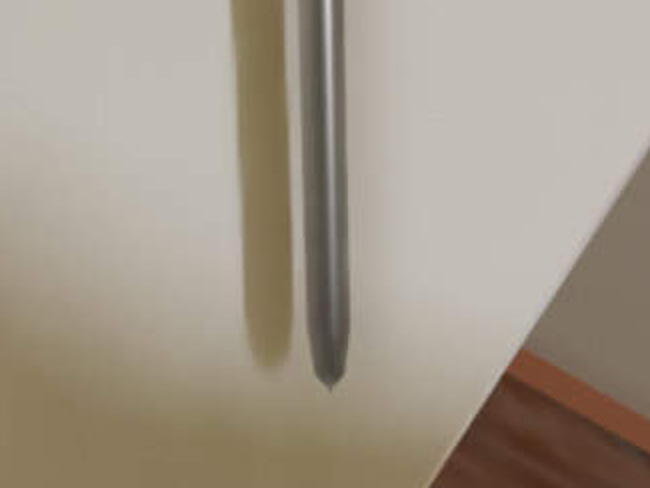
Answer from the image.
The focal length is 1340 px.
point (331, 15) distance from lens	3.4 inches.
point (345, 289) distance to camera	3.6 inches.
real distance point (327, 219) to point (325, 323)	0.3 inches.
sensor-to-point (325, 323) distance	3.6 inches.
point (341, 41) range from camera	3.5 inches.
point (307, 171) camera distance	3.5 inches.
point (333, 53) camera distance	3.4 inches.
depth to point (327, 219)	3.6 inches.
